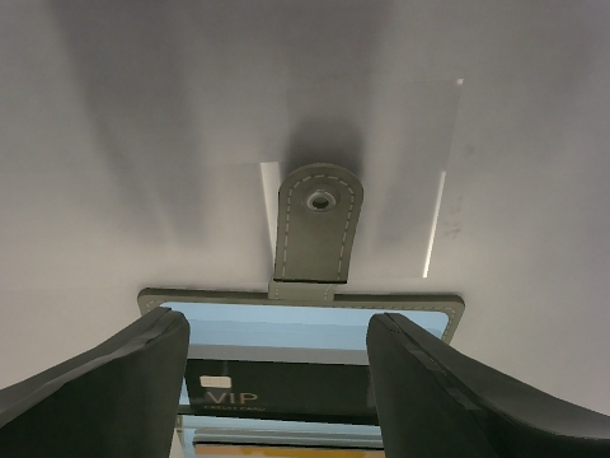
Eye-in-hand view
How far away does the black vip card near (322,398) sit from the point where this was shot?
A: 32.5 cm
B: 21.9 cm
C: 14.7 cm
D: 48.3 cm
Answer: B
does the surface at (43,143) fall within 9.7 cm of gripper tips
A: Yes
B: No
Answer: A
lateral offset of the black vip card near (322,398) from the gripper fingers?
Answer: Right: 1.7 cm
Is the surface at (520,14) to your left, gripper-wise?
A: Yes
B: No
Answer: B
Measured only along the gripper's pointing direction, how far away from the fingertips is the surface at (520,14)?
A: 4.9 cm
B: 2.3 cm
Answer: B
